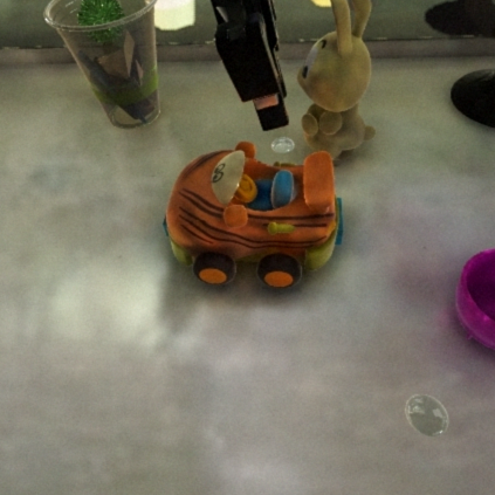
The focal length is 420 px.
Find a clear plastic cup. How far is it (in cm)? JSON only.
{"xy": [112, 73], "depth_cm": 36.2}
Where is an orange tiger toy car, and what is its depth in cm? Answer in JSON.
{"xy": [220, 228], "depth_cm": 26.1}
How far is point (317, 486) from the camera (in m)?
0.213
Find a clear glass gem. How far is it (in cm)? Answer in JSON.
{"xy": [435, 424], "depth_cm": 21.8}
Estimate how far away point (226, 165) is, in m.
0.272
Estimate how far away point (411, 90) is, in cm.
41.5
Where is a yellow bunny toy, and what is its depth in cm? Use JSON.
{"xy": [339, 55], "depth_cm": 28.8}
